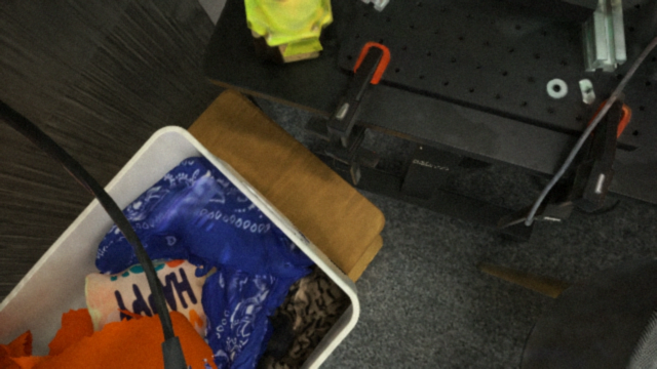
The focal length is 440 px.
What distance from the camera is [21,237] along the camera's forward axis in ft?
2.19

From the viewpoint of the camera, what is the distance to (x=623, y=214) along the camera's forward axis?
1.21 m

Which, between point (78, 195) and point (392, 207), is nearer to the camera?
point (78, 195)

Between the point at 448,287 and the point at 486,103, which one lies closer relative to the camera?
the point at 486,103

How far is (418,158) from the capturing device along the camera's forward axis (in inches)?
31.71

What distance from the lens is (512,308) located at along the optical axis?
1194mm

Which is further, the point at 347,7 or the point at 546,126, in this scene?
the point at 347,7

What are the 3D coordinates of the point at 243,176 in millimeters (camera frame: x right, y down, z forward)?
(-121, -11, 635)

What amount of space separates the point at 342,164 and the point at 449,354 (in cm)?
87.1

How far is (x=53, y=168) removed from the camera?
2.166ft

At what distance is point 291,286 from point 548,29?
38.1cm

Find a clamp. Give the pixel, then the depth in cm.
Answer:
[332, 128], 41.7 cm

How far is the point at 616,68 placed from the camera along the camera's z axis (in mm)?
414

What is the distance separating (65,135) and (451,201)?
904mm

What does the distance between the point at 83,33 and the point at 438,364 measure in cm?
109.8

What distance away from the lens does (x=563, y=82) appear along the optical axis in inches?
16.63

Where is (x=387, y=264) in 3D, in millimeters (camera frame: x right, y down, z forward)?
(166, 226, 1246)

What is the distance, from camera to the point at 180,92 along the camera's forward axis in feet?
2.79
